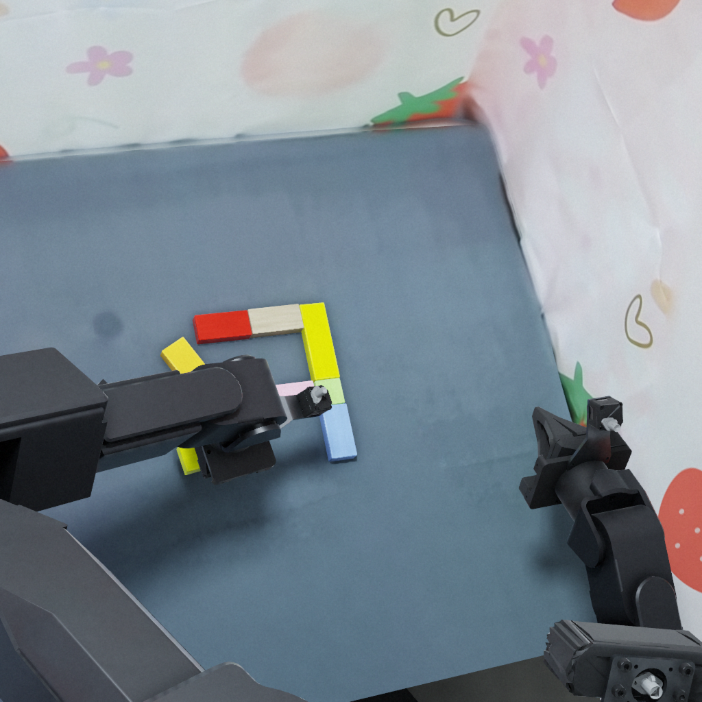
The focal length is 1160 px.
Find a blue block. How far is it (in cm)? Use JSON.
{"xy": [339, 422], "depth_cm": 129.8}
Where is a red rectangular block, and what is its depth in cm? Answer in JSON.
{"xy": [227, 331], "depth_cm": 129.8}
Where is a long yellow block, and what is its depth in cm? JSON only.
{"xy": [321, 366], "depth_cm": 131.6}
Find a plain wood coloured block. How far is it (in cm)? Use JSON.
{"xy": [267, 319], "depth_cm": 131.6}
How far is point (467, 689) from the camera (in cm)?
201.8
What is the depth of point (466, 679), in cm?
202.4
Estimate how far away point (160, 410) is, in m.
0.943
